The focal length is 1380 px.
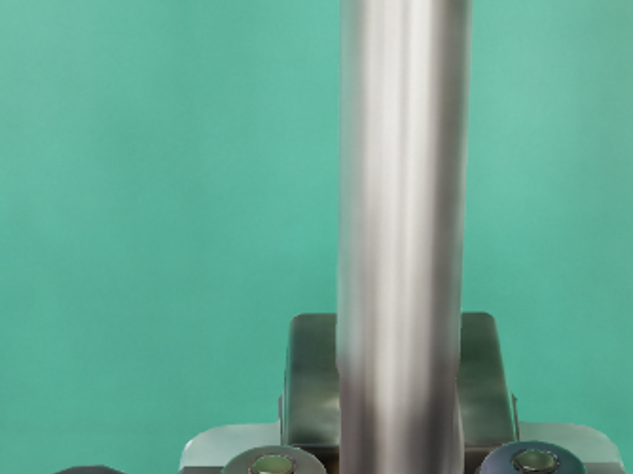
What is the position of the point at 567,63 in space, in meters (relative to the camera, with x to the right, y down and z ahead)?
(0.043, -0.030, 0.240)

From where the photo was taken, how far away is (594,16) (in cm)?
23.8

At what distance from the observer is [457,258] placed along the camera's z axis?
168mm

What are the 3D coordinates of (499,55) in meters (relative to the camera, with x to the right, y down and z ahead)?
(0.032, -0.031, 0.240)

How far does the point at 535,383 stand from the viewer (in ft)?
0.841

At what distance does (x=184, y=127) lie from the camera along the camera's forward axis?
245 millimetres

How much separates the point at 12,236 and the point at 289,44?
0.061 m

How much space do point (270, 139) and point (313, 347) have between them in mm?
72

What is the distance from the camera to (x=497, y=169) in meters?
0.245

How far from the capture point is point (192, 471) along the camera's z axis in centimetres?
15.9

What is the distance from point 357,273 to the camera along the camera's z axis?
16.7 centimetres

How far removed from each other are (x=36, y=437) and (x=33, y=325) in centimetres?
2.3

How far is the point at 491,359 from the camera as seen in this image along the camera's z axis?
177 mm

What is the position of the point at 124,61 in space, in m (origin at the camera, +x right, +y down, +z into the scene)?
(-0.033, -0.030, 0.242)

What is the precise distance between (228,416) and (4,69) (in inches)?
2.96

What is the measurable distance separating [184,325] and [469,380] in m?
0.094

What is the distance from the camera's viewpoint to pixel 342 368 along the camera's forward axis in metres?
0.173
